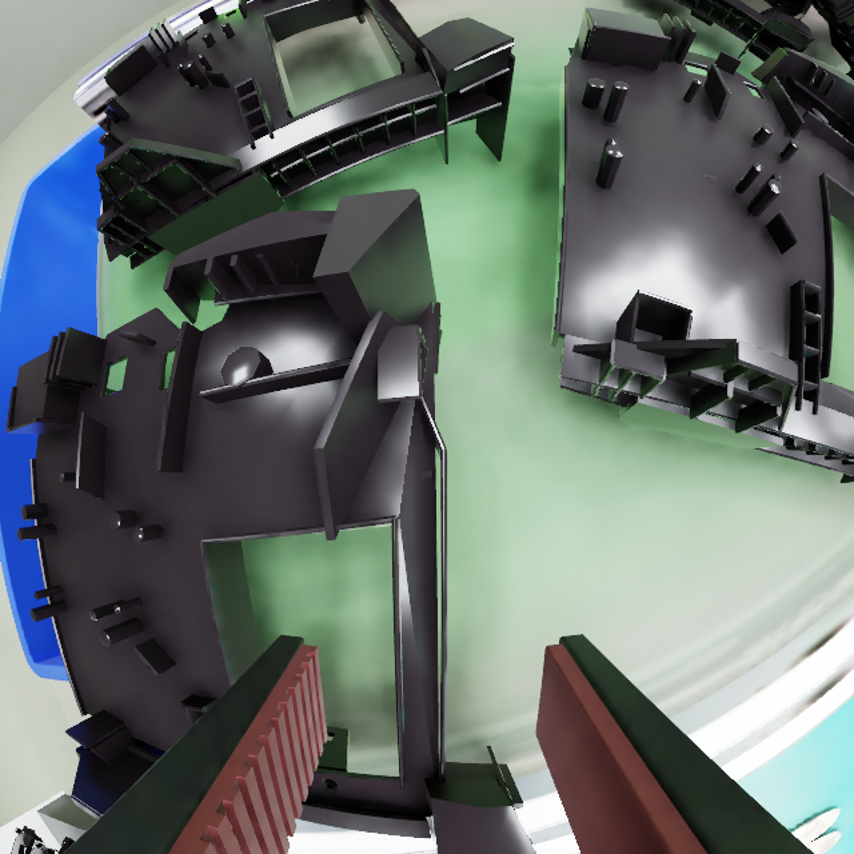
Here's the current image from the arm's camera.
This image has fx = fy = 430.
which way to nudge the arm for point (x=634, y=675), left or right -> Right
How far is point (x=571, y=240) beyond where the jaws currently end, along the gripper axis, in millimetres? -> 38 millimetres
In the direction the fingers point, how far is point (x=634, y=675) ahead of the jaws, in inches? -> 2.5 inches
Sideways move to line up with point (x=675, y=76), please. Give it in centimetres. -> 9.4 centimetres right
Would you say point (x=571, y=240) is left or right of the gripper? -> Right
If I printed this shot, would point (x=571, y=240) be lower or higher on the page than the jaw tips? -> Higher
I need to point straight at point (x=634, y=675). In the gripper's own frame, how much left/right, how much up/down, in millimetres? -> 76 millimetres right and 41 millimetres down
